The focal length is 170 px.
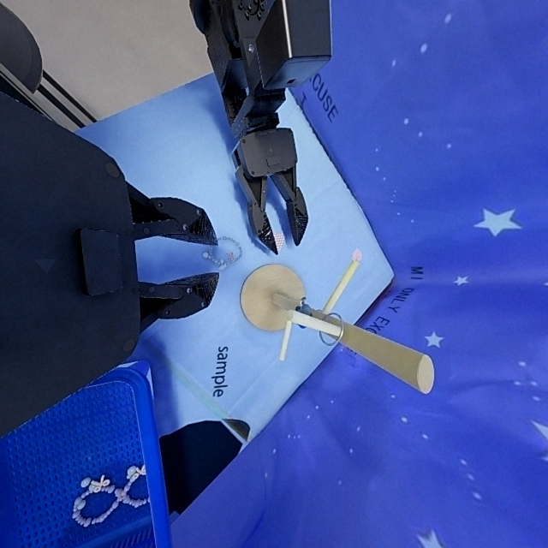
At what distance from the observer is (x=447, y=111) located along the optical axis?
0.208m

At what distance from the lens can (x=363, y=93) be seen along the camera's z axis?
260 mm

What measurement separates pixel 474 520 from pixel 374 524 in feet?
0.270

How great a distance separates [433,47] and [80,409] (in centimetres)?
66.2

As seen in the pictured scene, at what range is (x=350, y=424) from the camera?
0.251m

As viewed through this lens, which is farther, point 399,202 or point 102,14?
point 102,14

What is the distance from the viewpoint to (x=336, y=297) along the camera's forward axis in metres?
0.181

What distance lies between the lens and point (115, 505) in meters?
0.266

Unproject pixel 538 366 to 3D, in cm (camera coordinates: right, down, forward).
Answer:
(30.3, 10.6, 19.3)

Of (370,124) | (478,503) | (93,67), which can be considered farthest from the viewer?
(93,67)

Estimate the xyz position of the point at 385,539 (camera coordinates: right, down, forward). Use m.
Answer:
(0.101, 0.239, 0.151)

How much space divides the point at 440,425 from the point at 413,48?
44.3 centimetres

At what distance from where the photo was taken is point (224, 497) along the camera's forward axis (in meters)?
0.308

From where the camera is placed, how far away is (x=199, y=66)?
3.298 feet

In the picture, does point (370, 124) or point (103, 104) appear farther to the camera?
point (103, 104)

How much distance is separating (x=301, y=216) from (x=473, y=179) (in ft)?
0.799

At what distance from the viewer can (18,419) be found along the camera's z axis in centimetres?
4.1
